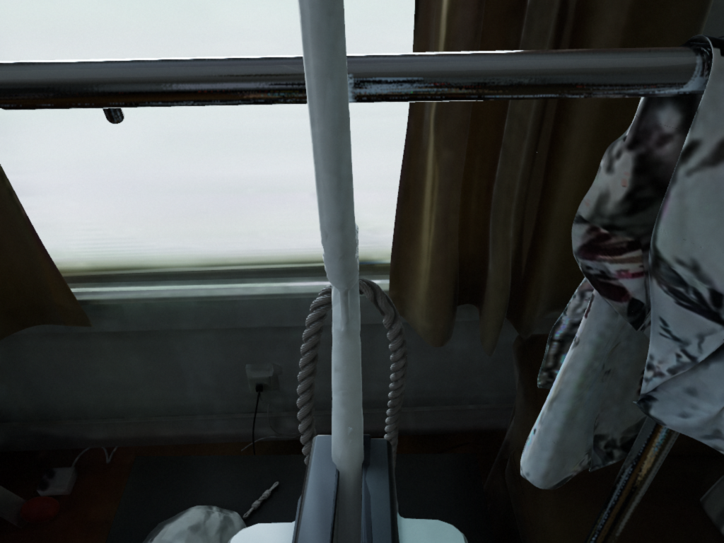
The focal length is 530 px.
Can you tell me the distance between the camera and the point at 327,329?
1684 mm

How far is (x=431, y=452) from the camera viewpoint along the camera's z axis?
194.6 cm

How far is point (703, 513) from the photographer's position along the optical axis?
1300 mm

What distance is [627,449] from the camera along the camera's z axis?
1.631ft

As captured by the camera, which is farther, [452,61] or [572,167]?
[572,167]

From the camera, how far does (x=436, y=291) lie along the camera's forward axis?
1235 millimetres

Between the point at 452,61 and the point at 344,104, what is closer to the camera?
the point at 344,104

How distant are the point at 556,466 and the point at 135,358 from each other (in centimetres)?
157.0

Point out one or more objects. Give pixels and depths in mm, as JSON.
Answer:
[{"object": "grey rope", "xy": [364, 285], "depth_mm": 331}, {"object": "clothes rack", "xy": [506, 69], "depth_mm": 235}, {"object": "white plastic hanger", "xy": [317, 26], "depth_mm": 78}]

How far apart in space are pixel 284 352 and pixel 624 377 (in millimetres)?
1371

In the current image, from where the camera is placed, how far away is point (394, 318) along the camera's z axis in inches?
13.74

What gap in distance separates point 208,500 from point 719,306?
131.5 cm

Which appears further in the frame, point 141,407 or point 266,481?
point 141,407

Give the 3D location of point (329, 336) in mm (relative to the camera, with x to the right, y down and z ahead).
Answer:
(-103, 209, 1704)

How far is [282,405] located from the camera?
6.248 feet

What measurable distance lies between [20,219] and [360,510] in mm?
1357

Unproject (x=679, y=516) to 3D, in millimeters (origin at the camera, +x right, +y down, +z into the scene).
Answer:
(771, 596, 1297)

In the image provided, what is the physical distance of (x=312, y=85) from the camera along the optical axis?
8.3 cm
